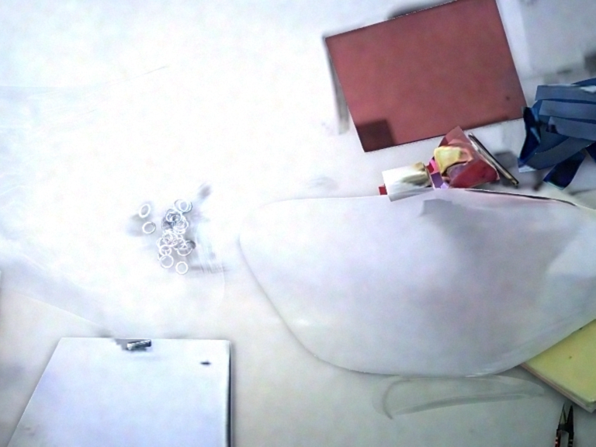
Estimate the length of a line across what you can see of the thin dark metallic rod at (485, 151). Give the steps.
True size ~ 8.9 cm
Opposite edges: (468, 133), (517, 185)
Size in the image = sqrt((517 - 468)**2 + (185 - 133)**2) = 71 px
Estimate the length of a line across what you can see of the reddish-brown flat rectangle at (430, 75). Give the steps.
True size ~ 21.0 cm
Opposite edges: (346, 100), (511, 52)
Size in the image = sqrt((511 - 346)**2 + (100 - 52)**2) = 172 px
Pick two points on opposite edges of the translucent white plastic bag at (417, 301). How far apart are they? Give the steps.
True size ~ 20.4 cm
Opposite edges: (417, 194), (417, 375)
Size in the image = 375 - 194 = 181 px
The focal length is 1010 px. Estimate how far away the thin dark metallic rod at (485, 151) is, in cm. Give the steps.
Distance from the camera = focal length * true size / size in the image = 1010 * 8.9 / 71 = 126.6 cm
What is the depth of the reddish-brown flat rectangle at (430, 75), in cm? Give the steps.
Distance from the camera = focal length * true size / size in the image = 1010 * 21.0 / 172 = 123.3 cm
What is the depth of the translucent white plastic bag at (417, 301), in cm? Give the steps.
Distance from the camera = focal length * true size / size in the image = 1010 * 20.4 / 181 = 113.8 cm
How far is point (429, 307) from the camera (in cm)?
109.8
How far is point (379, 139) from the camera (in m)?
1.268
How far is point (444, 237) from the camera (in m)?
1.102
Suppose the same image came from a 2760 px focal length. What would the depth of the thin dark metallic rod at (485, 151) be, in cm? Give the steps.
Distance from the camera = focal length * true size / size in the image = 2760 * 8.9 / 71 = 346.0 cm
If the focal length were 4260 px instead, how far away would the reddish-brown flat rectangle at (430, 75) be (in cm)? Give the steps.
Distance from the camera = focal length * true size / size in the image = 4260 * 21.0 / 172 = 520.1 cm
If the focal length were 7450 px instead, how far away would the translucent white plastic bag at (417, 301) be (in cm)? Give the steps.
Distance from the camera = focal length * true size / size in the image = 7450 * 20.4 / 181 = 839.7 cm
